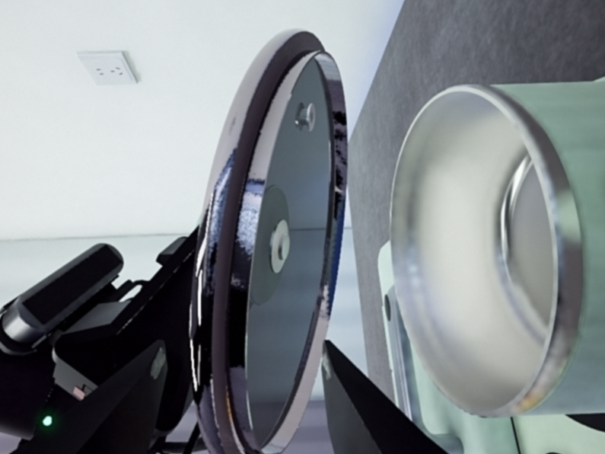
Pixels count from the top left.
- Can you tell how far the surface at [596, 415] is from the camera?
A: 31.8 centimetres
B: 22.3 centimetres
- B
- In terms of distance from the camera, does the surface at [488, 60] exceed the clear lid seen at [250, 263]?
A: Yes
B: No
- A
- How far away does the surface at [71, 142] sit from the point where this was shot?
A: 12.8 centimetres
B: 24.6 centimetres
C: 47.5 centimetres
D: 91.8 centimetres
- D
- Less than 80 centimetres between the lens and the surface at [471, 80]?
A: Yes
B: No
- A
